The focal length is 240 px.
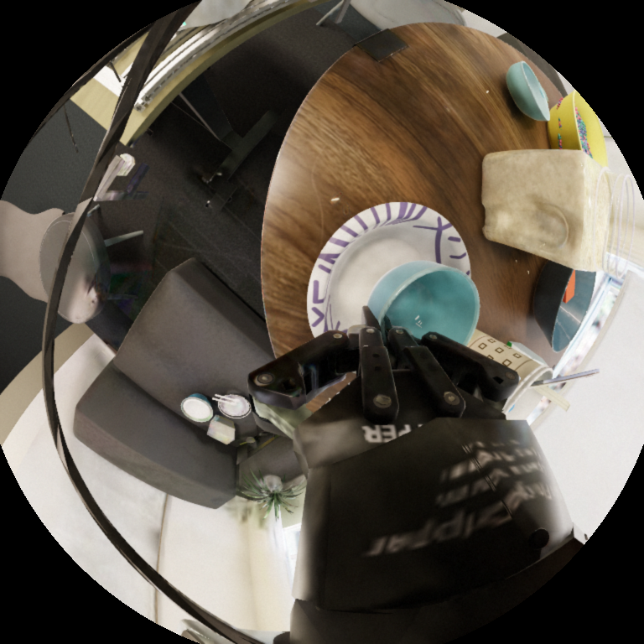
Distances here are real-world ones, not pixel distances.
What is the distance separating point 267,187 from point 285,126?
331 mm

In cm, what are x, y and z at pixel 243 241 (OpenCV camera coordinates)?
(-40.8, -42.2, 114.2)

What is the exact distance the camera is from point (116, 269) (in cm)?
102.3

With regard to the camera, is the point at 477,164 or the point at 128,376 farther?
the point at 128,376

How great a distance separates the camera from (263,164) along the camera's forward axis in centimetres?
98.4

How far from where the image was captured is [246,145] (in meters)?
0.830

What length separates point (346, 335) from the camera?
121mm

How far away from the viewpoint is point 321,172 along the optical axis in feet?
0.513

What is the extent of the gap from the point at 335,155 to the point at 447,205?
0.114 m

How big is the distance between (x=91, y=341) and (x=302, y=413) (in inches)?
73.48

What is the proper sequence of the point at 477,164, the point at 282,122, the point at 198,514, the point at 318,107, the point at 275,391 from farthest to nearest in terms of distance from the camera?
1. the point at 198,514
2. the point at 282,122
3. the point at 477,164
4. the point at 318,107
5. the point at 275,391

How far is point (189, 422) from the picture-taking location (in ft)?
3.741

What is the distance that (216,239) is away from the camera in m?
1.107

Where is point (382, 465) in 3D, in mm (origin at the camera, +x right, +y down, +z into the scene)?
(12, 28, 39)

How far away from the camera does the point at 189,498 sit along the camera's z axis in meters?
0.890

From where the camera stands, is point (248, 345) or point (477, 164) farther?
point (248, 345)

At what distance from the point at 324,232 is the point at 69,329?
1856mm
